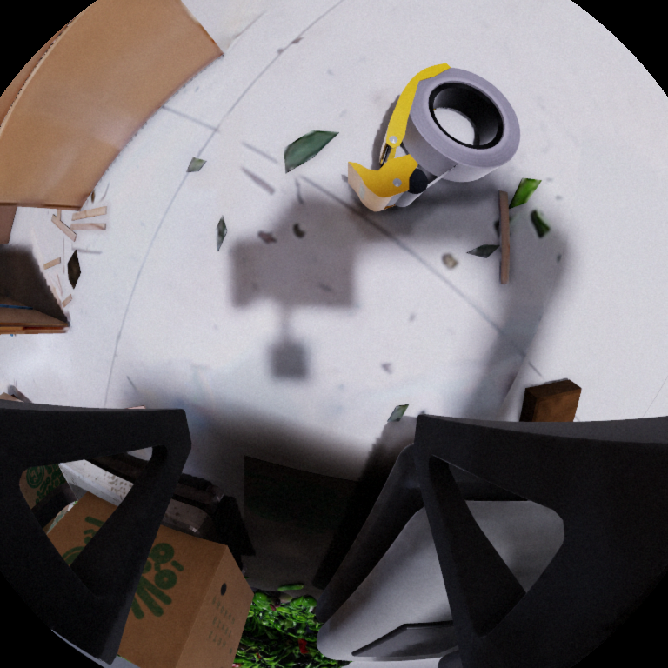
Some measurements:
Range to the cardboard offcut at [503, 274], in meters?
Around 0.251 meters.
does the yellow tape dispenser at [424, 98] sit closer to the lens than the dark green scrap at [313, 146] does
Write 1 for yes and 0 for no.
1
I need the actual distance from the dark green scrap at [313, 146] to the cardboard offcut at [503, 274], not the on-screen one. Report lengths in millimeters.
Around 231 millimeters.
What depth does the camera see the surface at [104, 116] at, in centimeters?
Around 17.3 centimeters.
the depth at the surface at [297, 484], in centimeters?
Around 34.9 centimeters.
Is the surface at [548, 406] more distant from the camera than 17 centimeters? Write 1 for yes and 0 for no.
1
